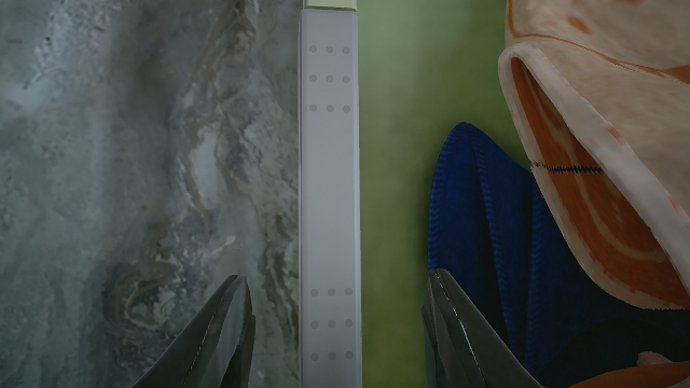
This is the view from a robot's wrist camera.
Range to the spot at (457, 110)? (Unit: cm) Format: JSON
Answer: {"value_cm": 18.1}
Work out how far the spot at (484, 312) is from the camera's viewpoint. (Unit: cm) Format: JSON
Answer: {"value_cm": 17.0}
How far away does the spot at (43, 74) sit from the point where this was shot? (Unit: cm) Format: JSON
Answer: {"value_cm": 16.3}
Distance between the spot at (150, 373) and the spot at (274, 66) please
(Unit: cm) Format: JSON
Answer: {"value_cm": 13.0}
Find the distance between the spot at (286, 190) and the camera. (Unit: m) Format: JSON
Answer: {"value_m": 0.172}
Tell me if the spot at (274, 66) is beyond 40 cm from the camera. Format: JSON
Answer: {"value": false}
